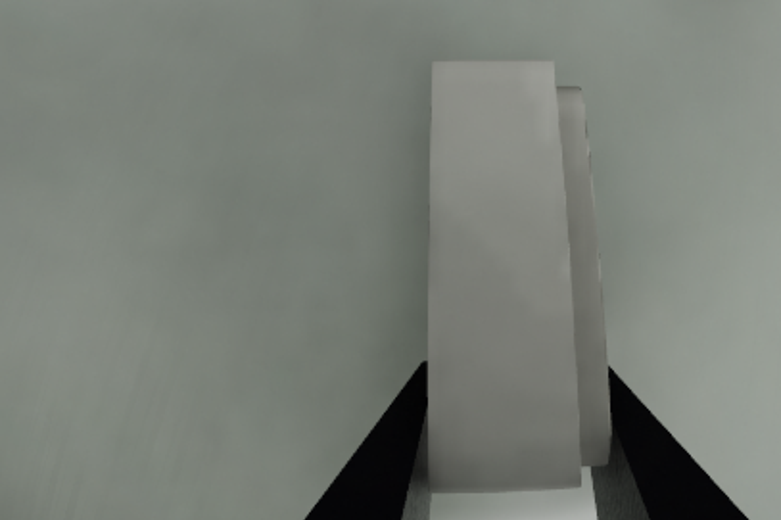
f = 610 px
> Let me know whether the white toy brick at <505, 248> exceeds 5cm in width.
no
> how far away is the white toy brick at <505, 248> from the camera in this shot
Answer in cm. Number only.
8.2
